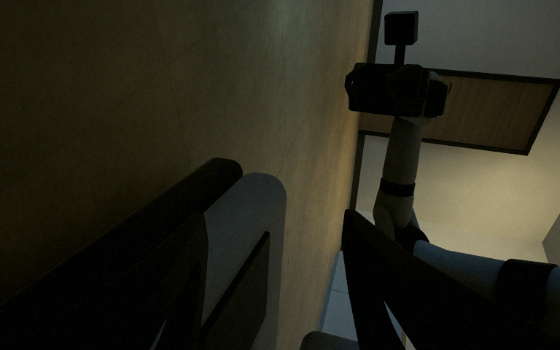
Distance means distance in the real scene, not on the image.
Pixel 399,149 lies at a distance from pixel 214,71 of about 37 centimetres.
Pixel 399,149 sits 67 centimetres from the camera.
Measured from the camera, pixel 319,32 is 160 centimetres away.
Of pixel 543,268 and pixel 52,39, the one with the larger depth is pixel 543,268.
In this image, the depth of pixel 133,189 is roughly 53 centimetres.
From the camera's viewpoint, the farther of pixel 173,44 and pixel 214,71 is pixel 214,71.
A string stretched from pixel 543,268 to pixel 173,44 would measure 62 centimetres.
